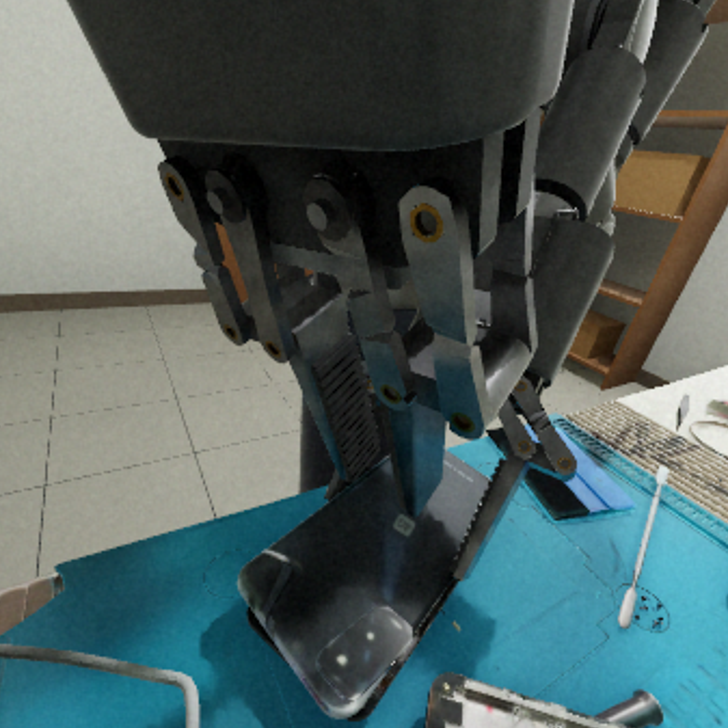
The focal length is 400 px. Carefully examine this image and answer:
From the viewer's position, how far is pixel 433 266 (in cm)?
6.8

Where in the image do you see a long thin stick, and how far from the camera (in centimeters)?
[625,608], 19.6 centimeters

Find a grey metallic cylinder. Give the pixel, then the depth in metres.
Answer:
(651,716), 0.143 metres

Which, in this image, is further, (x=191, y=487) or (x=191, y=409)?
(x=191, y=409)

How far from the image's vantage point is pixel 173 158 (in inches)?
3.90

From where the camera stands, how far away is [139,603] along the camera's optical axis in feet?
0.599

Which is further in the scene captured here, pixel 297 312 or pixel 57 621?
pixel 57 621

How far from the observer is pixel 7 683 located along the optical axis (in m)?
0.150

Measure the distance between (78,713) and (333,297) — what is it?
18.2 centimetres

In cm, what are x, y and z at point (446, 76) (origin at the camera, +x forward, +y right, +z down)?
(5.1, 1.0, -3.2)

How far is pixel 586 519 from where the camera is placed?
0.257m

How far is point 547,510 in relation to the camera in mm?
258

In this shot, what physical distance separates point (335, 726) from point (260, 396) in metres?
1.657

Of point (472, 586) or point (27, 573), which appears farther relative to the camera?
point (27, 573)

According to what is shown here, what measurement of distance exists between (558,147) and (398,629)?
26.1 cm

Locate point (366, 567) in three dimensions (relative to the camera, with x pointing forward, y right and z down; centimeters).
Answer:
(18.8, 0.2, 10.3)

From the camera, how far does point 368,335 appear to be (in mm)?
89

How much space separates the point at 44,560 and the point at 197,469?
0.430m

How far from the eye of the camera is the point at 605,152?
232mm
